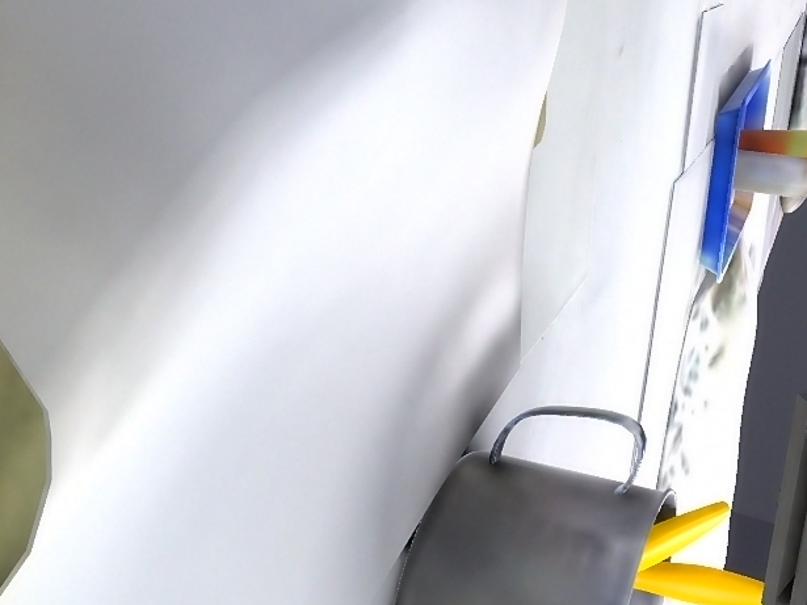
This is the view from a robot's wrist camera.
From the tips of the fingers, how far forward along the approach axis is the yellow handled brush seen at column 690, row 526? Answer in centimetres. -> 28.8 centimetres
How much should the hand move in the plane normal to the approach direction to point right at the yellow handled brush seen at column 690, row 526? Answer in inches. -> right: 6.5 inches, down: 8.3 inches
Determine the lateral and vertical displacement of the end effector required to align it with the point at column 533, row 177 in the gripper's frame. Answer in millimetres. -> right: 98 millimetres, down: 63 millimetres
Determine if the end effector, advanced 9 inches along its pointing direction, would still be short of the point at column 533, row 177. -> yes
